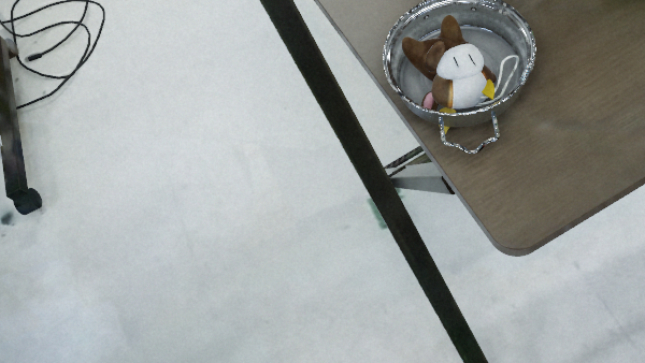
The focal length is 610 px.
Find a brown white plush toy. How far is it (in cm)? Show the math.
Pixel: (457, 68)
Edges: (447, 15), (479, 106)
Apparent size = sqrt((479 - 447)^2 + (106 - 15)^2) = 96 px
Physical size ≈ 6.7 cm
Distance from the camera = focal length * physical size / apparent size = 610 * 6.7 / 96 = 42.6 cm
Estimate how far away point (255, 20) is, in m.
1.454
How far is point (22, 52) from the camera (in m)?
1.607
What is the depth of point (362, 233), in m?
1.133
